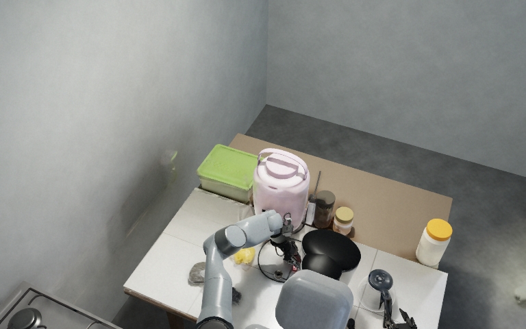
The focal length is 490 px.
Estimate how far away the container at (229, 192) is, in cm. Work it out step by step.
Physical size ≈ 24.9 cm
Edges: (202, 185), (251, 195)
Size in the image = √((251 - 202)² + (195 - 185)²) = 50 px
Distance from the camera = focal length × physical size / size in the image = 490 × 24.9 / 50 = 244.0 cm
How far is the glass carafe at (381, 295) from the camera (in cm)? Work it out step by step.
Physical size ≈ 13.6 cm
Edges: (368, 309), (393, 285)
Size in the image = √((393 - 368)² + (309 - 285)²) = 35 px
Distance from the camera = focal length × physical size / size in the image = 490 × 13.6 / 35 = 190.4 cm
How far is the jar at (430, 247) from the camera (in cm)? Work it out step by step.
Physical size ≈ 10.3 cm
Edges: (419, 243), (443, 253)
Size in the image = √((443 - 419)² + (253 - 243)²) = 26 px
Distance from the camera = focal length × physical size / size in the image = 490 × 10.3 / 26 = 194.1 cm
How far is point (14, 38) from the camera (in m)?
1.597
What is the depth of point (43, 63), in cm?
174.7
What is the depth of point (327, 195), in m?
2.159
